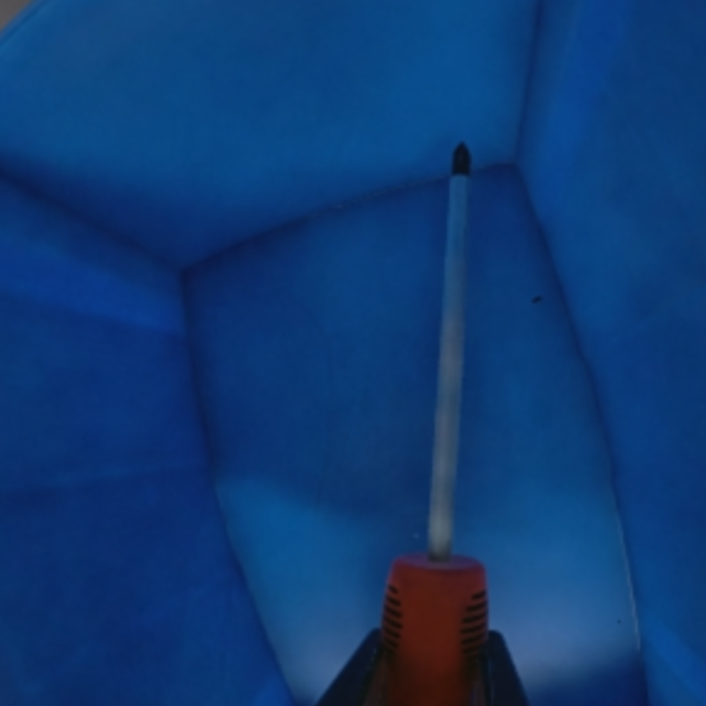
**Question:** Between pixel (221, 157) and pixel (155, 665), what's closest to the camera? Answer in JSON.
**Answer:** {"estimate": "pixel (155, 665)"}

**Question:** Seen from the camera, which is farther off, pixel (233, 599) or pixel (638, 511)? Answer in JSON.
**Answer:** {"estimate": "pixel (233, 599)"}

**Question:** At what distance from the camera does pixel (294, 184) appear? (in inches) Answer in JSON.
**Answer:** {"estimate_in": 5.0}

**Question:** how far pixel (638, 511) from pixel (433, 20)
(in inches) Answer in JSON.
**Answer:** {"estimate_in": 5.1}

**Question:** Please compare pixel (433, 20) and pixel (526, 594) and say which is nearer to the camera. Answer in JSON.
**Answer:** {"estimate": "pixel (433, 20)"}

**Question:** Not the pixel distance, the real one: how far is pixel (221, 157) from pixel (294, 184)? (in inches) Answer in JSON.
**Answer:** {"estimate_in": 1.0}

